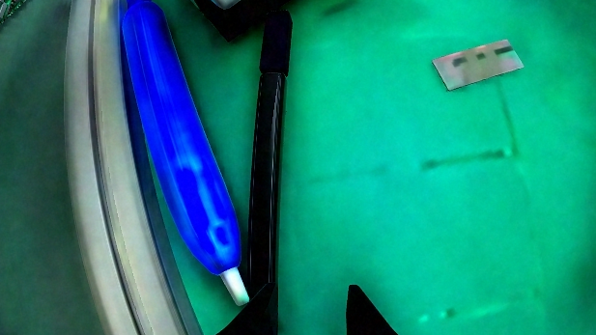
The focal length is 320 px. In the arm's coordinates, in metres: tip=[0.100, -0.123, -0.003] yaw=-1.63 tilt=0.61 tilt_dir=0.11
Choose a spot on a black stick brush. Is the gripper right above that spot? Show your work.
Black stick brush: at (265, 254)
Spot straight below the gripper: (320, 286)
Offset right in the image ~ -0.022 m
Offset up in the image ~ 0.013 m
Image right, in the arm's axes = (cos(yaw), sin(yaw)) = (cos(-1.63), sin(-1.63)) = (-0.059, -0.998)
Image up, in the arm's axes = (-sin(yaw), cos(yaw)) = (0.998, -0.059)
Move = offset right * image right + offset up * image up = -0.022 * (-0.059, -0.998) + 0.013 * (0.998, -0.059) = (0.014, 0.021) m
Goal = tip + move = (0.100, -0.123) + (0.014, 0.021) = (0.114, -0.102) m
Distance to move = sqrt(0.014**2 + 0.021**2) = 0.025 m
Lined up (within 0.02 m)? 0.025 >= 0.02, so no
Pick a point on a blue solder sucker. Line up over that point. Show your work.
Blue solder sucker: at (214, 248)
Spot straight below the gripper: (320, 286)
Offset right in the image ~ -0.038 m
Offset up in the image ~ 0.015 m
Image right, in the arm's axes = (cos(yaw), sin(yaw)) = (cos(-1.63), sin(-1.63)) = (-0.059, -0.998)
Image up, in the arm's axes = (-sin(yaw), cos(yaw)) = (0.998, -0.059)
Move = offset right * image right + offset up * image up = -0.038 * (-0.059, -0.998) + 0.015 * (0.998, -0.059) = (0.017, 0.037) m
Goal = tip + move = (0.100, -0.123) + (0.017, 0.037) = (0.117, -0.086) m
Distance to move = sqrt(0.017**2 + 0.037**2) = 0.041 m
Lined up before the move (within 0.02 m)? 0.041 >= 0.02, so no
